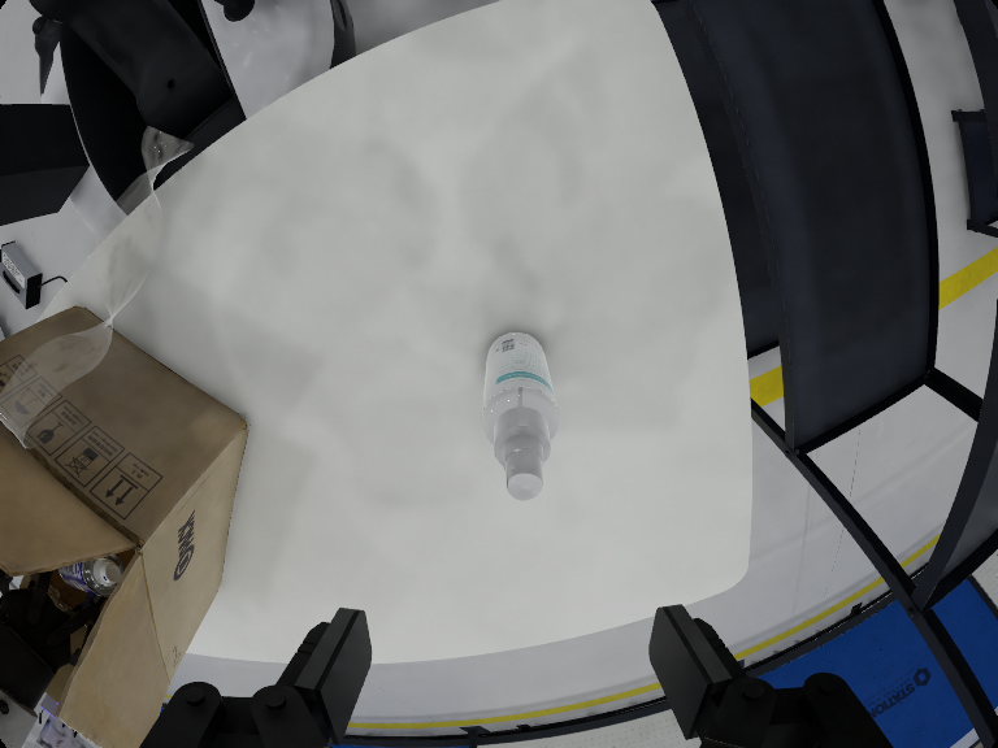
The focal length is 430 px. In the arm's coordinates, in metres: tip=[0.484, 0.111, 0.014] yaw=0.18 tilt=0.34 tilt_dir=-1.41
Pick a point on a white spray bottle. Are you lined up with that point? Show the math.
White spray bottle: pixel (515, 383)
Spot straight below the gripper: (508, 463)
Offset right in the picture ≈ 0.004 m
Offset up in the picture ≈ 0.027 m
Picture right, in the arm's axes = (cos(yaw), sin(yaw)) = (cos(0.18), sin(0.18)) = (0.984, 0.179)
Picture up, in the arm's axes = (-sin(yaw), cos(yaw)) = (-0.179, 0.984)
Move = offset right * picture right + offset up * picture up = 0.004 * (0.984, 0.179) + 0.027 * (-0.179, 0.984) = (-0.001, 0.027) m
Target = tip + move = (0.484, 0.111) + (-0.001, 0.027) = (0.483, 0.138) m
Length of the move = sqrt((-0.001)^2 + 0.027^2) = 0.027 m
Lined up (within 0.02 m)? 0.027 >= 0.02, so no
